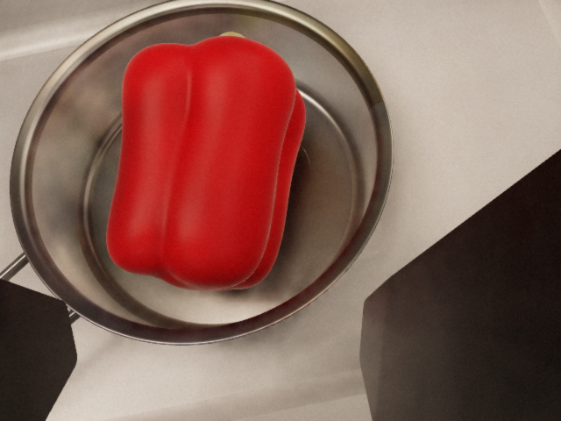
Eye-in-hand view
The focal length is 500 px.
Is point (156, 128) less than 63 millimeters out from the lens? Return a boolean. False
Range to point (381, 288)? 62 millimeters
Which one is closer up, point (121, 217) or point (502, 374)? Point (502, 374)
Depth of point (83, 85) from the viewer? 143 millimeters
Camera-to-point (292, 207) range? 147 millimeters
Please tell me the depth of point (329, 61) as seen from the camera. 138 millimeters
